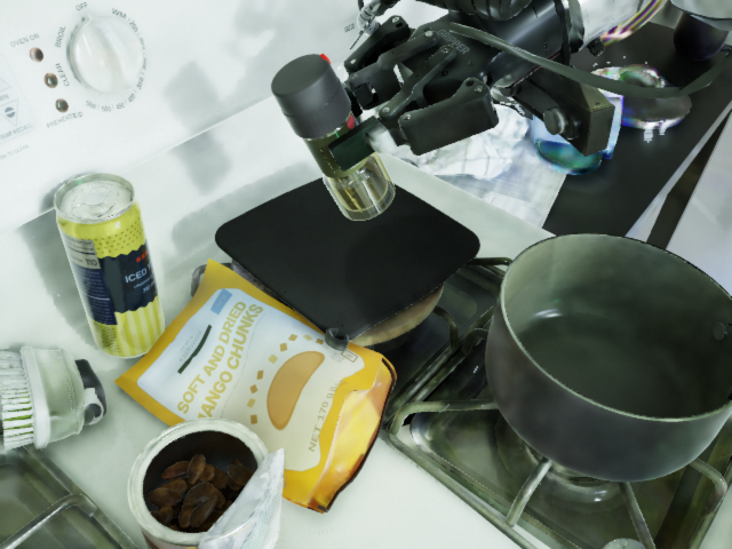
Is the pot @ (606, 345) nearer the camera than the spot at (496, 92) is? yes
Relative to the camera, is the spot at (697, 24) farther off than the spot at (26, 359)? yes
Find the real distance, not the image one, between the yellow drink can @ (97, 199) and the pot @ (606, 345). 39.4 cm
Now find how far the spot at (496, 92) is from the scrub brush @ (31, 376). 92.7 cm
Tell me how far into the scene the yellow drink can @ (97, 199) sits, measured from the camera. 48.1 cm
